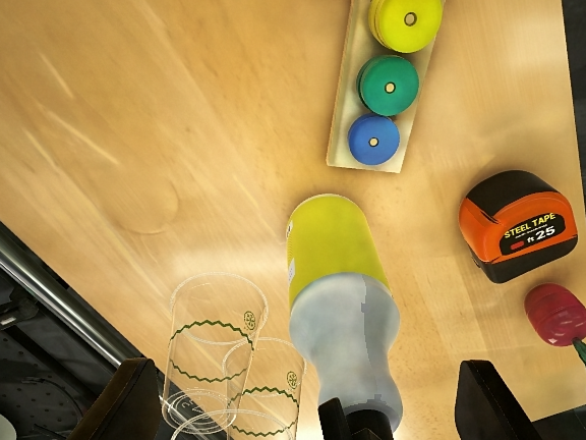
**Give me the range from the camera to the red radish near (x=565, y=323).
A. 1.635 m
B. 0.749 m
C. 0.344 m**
C

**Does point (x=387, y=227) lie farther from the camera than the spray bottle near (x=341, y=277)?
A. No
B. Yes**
B

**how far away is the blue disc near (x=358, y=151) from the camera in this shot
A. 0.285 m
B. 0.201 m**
A

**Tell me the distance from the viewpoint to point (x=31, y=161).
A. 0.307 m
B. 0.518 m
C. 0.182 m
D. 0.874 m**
A

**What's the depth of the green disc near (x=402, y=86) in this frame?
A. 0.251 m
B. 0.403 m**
A

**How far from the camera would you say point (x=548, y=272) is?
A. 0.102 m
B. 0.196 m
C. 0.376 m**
C

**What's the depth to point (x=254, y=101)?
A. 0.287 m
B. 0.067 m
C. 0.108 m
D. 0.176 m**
A

